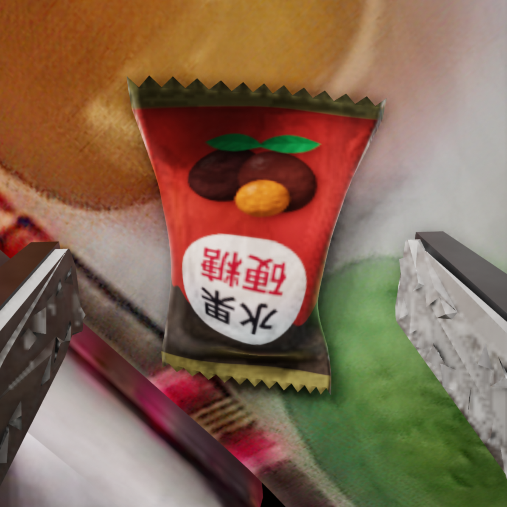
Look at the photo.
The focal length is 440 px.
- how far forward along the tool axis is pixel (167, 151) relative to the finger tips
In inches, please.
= 0.5
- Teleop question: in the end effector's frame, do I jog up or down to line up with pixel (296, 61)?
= up
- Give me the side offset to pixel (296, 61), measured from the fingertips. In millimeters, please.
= right: 11
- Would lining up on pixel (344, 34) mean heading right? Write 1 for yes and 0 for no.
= 1
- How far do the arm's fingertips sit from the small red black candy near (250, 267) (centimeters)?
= 1.3
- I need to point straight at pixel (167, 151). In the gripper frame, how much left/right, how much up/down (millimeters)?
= left: 12 / up: 19
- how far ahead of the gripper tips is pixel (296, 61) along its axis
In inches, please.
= 1.0
